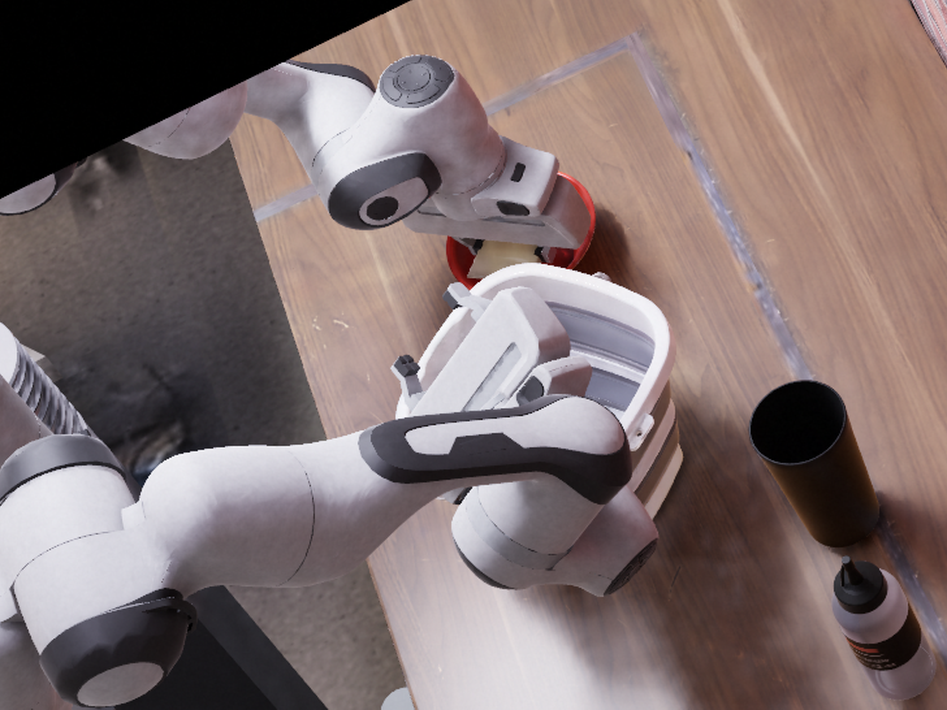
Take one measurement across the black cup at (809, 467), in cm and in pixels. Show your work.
True size ≈ 8.2 cm
Opposite edges: (775, 479), (859, 450)
Size in pixels = √((859 − 775)² + (479 − 450)²) = 89 px
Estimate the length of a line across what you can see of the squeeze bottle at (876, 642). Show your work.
True size ≈ 6.2 cm
Opposite edges: (854, 654), (918, 622)
Size in pixels = √((918 − 854)² + (654 − 622)²) = 72 px
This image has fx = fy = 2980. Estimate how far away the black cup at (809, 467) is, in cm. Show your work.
Depth = focal length × true size / size in pixels = 2980 × 8.2 / 89 = 274.6 cm
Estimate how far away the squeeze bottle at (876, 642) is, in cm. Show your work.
Depth = focal length × true size / size in pixels = 2980 × 6.2 / 72 = 256.6 cm
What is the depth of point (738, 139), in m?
3.092
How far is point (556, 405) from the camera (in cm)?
243.5
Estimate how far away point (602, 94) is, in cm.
318.9
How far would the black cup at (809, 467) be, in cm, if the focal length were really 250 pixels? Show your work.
Depth = focal length × true size / size in pixels = 250 × 8.2 / 89 = 23.0 cm
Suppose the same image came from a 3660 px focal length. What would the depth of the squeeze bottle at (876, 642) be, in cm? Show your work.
Depth = focal length × true size / size in pixels = 3660 × 6.2 / 72 = 315.2 cm
